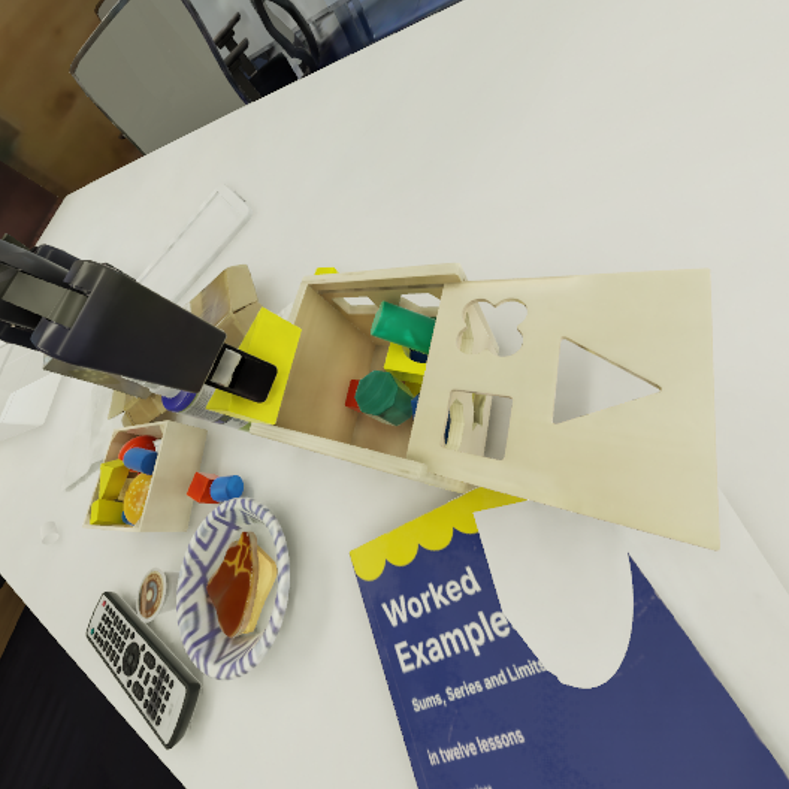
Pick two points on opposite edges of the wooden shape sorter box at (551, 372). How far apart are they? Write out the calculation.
Real span: about 26.2 cm
Edge pixels: (289, 313), (714, 410)
Apparent span = sqrt((714 - 289)^2 + (410 - 313)^2) = 436 px
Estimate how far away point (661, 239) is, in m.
0.305
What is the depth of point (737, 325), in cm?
25.7
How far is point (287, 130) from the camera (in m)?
0.755
